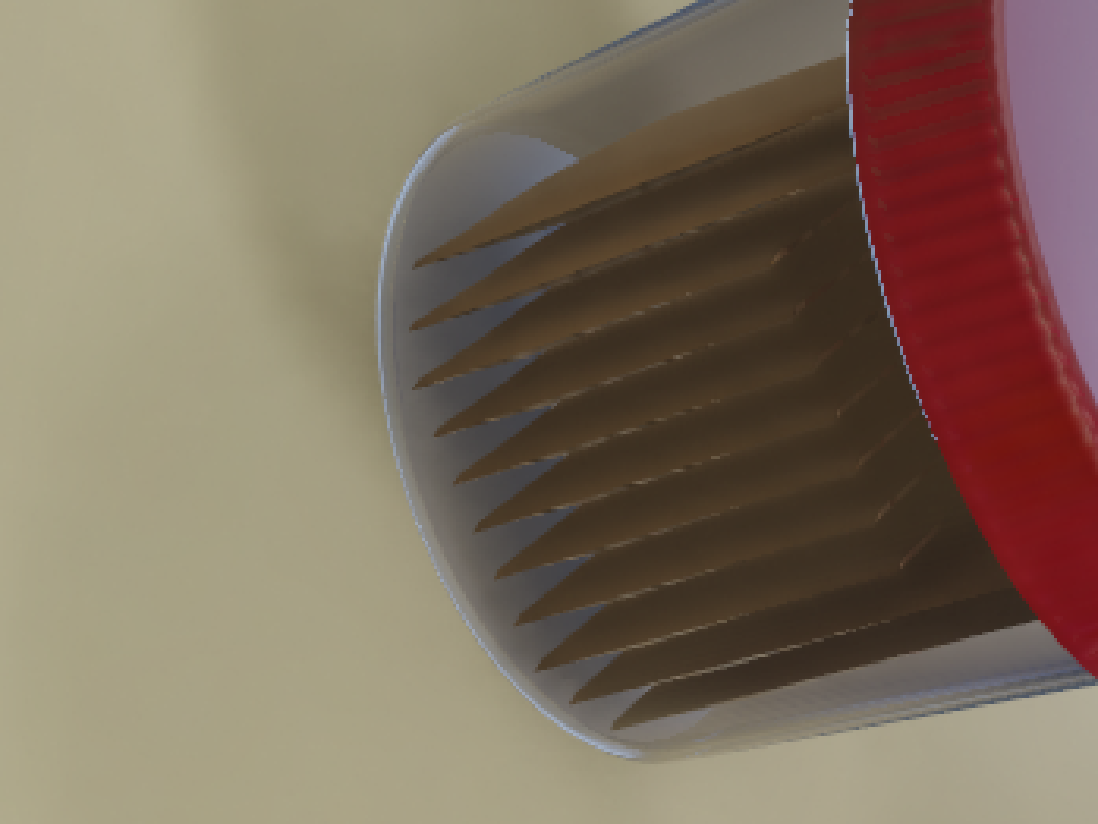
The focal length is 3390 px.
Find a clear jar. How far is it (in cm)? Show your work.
Position in the image: (677, 595)
Endpoints: (589, 53), (798, 738)
Size in the image = √((798 - 589)² + (738 - 53)²) = 716 px
Real size ≈ 7.6 cm
Distance from the camera = focal length × real size / size in the image = 3390 × 7.6 / 716 = 36.0 cm
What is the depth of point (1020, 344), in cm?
31.1
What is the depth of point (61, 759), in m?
0.31
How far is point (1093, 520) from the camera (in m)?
0.32
